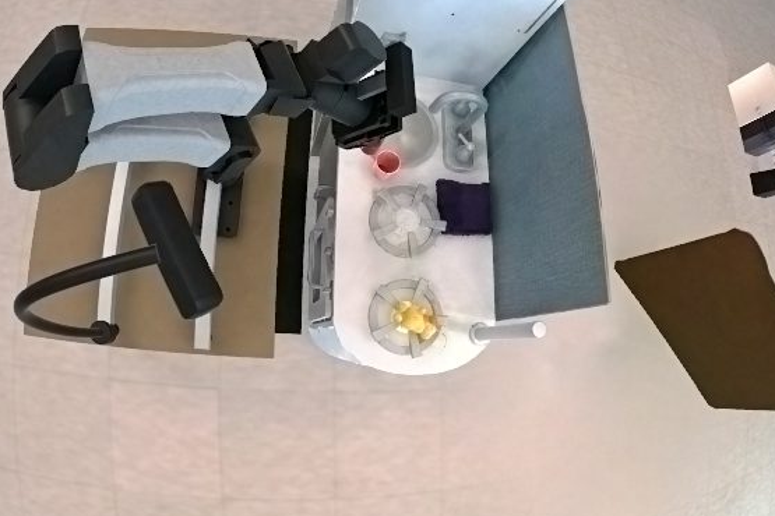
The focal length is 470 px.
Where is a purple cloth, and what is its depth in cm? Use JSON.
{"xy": [460, 198], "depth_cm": 87.9}
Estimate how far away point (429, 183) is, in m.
0.88
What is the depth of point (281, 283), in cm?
122.8
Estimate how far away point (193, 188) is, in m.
0.65
